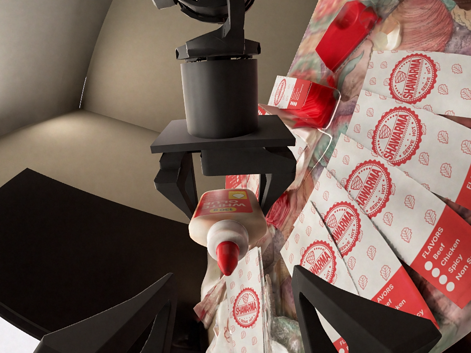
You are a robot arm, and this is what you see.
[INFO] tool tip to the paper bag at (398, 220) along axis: 6.7 centimetres
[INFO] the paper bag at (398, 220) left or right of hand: right
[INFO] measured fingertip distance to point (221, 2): 16.0 centimetres
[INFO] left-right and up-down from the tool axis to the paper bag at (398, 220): right by 16.8 centimetres, down by 1.1 centimetres
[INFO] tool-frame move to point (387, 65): right by 21.5 centimetres, up by 16.8 centimetres, forward by 16.7 centimetres
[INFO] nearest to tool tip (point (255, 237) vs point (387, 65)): point (255, 237)
